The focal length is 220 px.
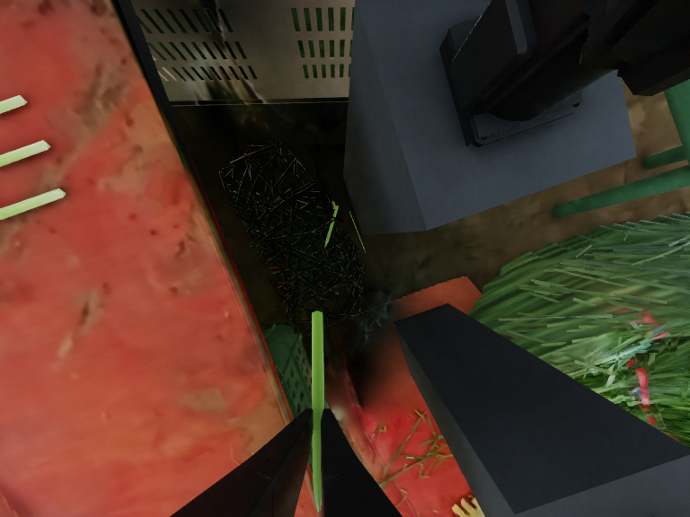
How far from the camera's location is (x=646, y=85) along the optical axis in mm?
65

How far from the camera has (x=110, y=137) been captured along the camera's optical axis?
12.5cm

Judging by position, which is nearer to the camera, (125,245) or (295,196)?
(125,245)

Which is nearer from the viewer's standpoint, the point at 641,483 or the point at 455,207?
the point at 455,207

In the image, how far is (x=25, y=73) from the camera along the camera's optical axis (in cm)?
12.0

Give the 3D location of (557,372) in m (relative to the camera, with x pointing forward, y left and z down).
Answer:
(0.256, -0.251, 0.134)

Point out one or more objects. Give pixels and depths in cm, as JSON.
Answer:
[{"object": "green onion stalk", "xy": [26, 204], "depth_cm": 12.3}, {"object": "low stool", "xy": [657, 181], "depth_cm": 35.2}]

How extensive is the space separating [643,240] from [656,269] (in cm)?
12.1

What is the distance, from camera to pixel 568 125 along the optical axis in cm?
13.4

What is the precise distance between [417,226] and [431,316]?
15.51 inches

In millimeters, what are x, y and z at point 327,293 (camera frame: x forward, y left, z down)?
(488, 39, 80)

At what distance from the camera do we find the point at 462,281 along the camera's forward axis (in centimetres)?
51.8

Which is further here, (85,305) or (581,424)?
(581,424)

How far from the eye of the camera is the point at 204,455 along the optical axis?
0.482ft

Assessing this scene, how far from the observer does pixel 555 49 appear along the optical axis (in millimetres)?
79

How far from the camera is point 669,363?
35.1 cm

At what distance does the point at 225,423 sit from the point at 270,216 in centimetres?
38.4

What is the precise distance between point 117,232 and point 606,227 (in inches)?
33.24
